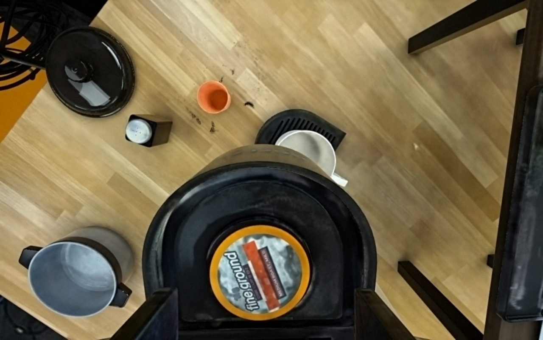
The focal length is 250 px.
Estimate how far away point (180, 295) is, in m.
0.132
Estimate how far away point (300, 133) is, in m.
0.340
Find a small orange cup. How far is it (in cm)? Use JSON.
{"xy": [219, 96], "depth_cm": 36.8}
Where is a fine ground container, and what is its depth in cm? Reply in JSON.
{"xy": [263, 262], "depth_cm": 12.1}
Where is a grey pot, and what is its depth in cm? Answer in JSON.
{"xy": [87, 274], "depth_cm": 42.3}
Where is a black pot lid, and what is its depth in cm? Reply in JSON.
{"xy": [80, 80], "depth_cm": 33.0}
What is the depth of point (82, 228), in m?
0.399
